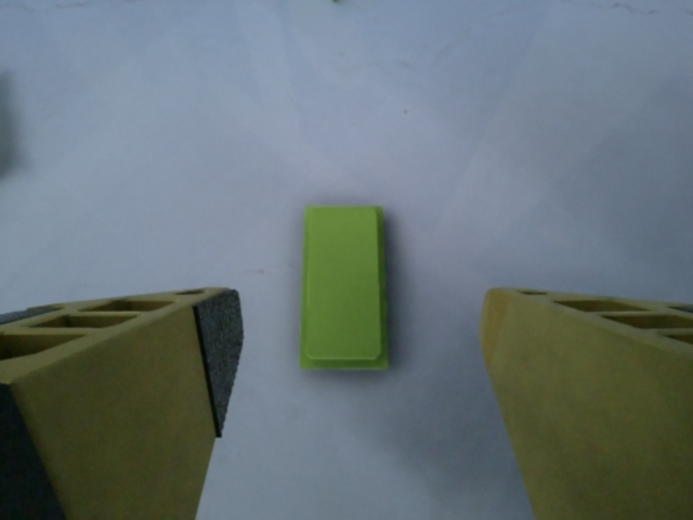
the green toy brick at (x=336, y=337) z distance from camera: 5.6 inches
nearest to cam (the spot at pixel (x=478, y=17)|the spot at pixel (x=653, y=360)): The spot at pixel (x=653, y=360)
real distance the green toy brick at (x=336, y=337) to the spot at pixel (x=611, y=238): 4.9 inches
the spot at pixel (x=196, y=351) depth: 2.8 inches
